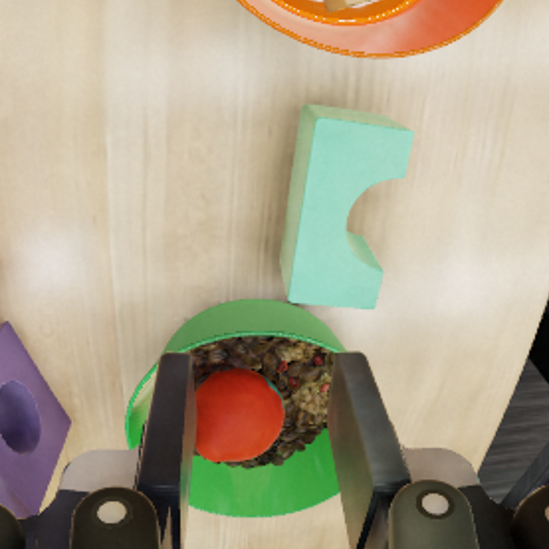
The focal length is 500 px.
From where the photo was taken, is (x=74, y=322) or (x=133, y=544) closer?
(x=133, y=544)

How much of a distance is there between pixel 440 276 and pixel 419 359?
0.168 ft

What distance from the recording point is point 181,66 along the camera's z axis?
19.5cm

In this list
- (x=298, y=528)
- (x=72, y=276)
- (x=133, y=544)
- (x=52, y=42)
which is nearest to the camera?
(x=133, y=544)

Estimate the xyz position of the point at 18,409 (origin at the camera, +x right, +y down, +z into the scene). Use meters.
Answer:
(-0.139, 0.075, 0.245)

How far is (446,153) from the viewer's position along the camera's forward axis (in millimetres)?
219

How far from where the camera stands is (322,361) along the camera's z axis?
0.796 ft

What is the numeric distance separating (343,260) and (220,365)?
0.278 feet

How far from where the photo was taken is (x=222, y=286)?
0.791 feet

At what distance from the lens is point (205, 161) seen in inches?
8.41

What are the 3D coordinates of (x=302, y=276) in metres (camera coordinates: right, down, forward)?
(0.011, 0.001, 0.198)

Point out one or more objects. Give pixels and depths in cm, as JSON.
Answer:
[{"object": "small green block", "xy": [367, 151], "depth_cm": 17.7}, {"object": "purple block", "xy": [18, 444], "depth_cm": 23.6}]

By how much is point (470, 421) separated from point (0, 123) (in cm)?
31.1

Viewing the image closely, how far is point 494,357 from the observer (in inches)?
10.75

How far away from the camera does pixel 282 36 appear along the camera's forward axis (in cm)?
19.2

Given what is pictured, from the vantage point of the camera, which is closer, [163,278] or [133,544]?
[133,544]

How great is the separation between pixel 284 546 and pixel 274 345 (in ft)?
0.666

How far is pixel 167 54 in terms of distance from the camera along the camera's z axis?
0.630 ft
